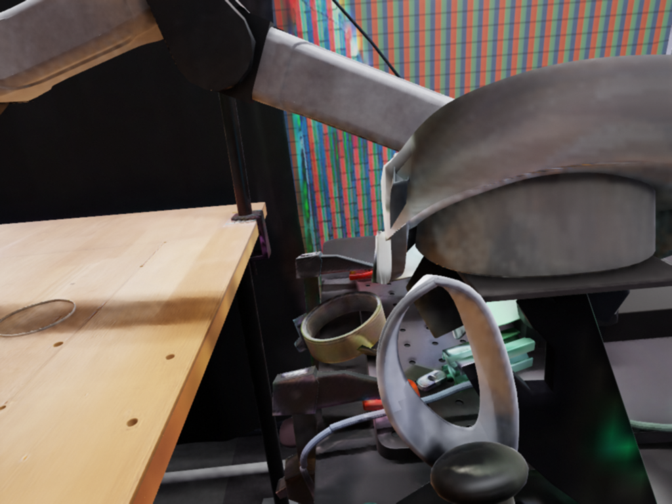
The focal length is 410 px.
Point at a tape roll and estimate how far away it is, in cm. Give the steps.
Location: (357, 342)
Edges: (303, 335), (385, 319)
Span in pixels = √((385 − 303)² + (335 − 319)²) = 84 px
True span ≈ 8.0 cm
Distance from the camera = focal length × true span ÷ span in pixels = 410 × 8.0 ÷ 84 = 39.0 cm
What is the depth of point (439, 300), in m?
0.216
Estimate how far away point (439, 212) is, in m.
0.187
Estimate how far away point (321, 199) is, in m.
1.181
